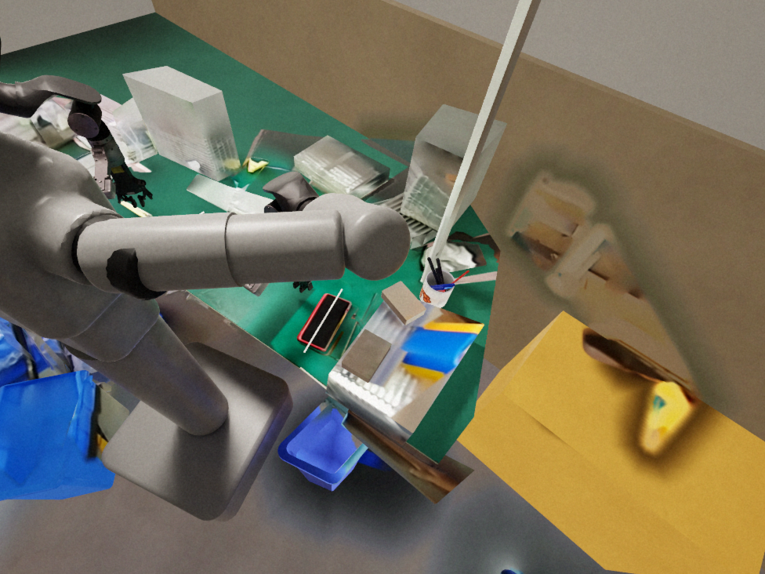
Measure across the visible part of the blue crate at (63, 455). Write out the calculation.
Actual size ≈ 42.6 cm
Edges: (42, 378), (51, 499)
Size in the image = √((51 - 42)² + (499 - 378)²) = 121 px
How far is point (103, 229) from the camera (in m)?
0.40
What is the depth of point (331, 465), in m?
0.99
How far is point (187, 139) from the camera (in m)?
1.12
